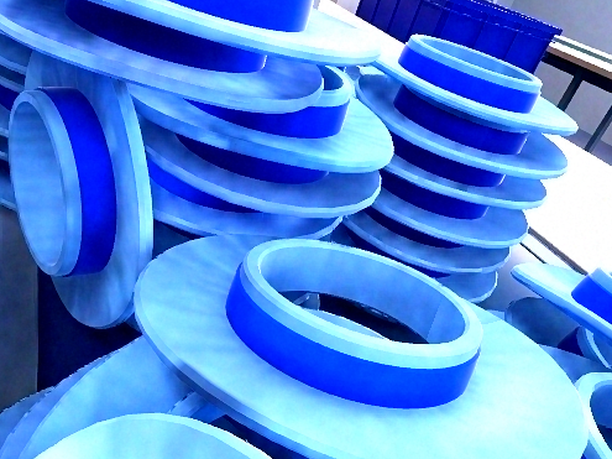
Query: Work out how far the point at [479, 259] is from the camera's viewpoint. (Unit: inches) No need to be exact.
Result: 13
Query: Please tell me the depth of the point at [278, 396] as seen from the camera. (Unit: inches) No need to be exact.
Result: 5
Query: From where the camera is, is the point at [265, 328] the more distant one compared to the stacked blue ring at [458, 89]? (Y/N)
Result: N
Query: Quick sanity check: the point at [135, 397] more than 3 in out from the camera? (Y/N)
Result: Y
